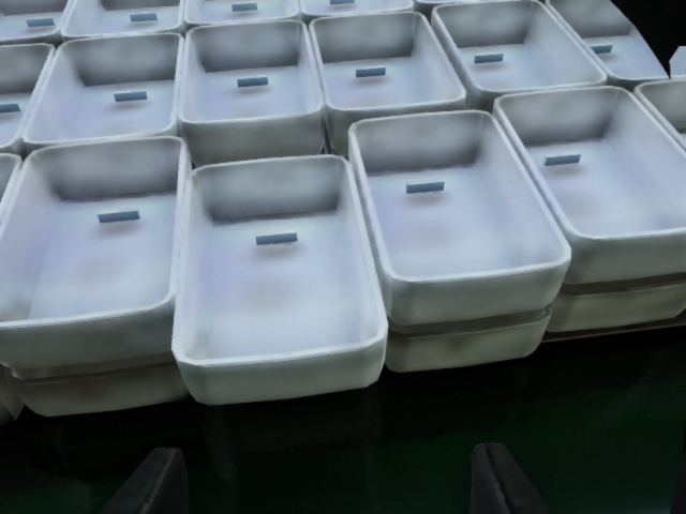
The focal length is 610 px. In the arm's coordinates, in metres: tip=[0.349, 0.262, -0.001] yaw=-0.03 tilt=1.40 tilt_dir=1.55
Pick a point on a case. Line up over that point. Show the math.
Case: pixel (257, 302)
Going straight down, the gripper lands: below the image
Error right in the image ≈ -0.017 m
Error up in the image ≈ 0.038 m
Image right, in the arm's axes = (cos(yaw), sin(yaw)) = (cos(-0.03), sin(-0.03)) = (1.000, -0.030)
Image up, in the arm's axes = (-sin(yaw), cos(yaw)) = (0.030, 1.000)
Move = error right × image right + error up × image up = -0.017 × (1.000, -0.030) + 0.038 × (0.030, 1.000) = (-0.016, 0.039) m
Target = tip + move = (0.349, 0.262) + (-0.016, 0.039) = (0.333, 0.301) m
Distance to move = √((-0.016)² + 0.039²) = 0.042 m
Lined up before moving (within 0.02 m)? 0.042 ≥ 0.02, so no
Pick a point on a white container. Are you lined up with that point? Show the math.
White container: pixel (458, 212)
Going straight down, the gripper lands: below the image
Error right in the image ≈ 0.031 m
Error up in the image ≈ 0.067 m
Image right, in the arm's axes = (cos(yaw), sin(yaw)) = (cos(-0.03), sin(-0.03)) = (1.000, -0.030)
Image up, in the arm's axes = (-sin(yaw), cos(yaw)) = (0.030, 1.000)
Move = error right × image right + error up × image up = 0.031 × (1.000, -0.030) + 0.067 × (0.030, 1.000) = (0.033, 0.066) m
Target = tip + move = (0.349, 0.262) + (0.033, 0.066) = (0.382, 0.328) m
Distance to move = √(0.033² + 0.066²) = 0.074 m
Lined up (within 0.02 m)? 0.074 ≥ 0.02, so no
